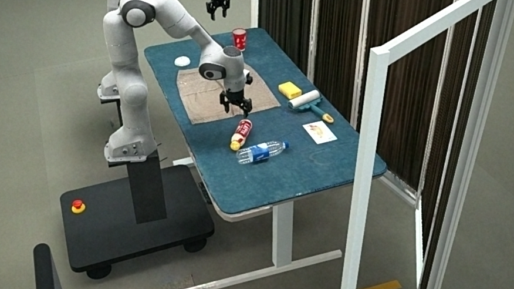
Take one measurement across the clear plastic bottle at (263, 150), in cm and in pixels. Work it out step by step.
Actual size ≈ 20.8 cm
Endpoints: (237, 157), (284, 145)
Apparent size = √((284 − 237)² + (157 − 145)²) = 49 px
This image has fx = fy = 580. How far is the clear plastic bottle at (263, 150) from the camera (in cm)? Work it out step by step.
Distance from the camera = focal length × actual size ÷ apparent size = 580 × 20.8 ÷ 49 = 246.2 cm
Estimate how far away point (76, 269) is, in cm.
269.7
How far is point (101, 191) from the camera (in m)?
3.12
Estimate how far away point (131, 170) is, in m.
2.46
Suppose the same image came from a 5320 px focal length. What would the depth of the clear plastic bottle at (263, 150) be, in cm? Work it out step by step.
Distance from the camera = focal length × actual size ÷ apparent size = 5320 × 20.8 ÷ 49 = 2258.3 cm
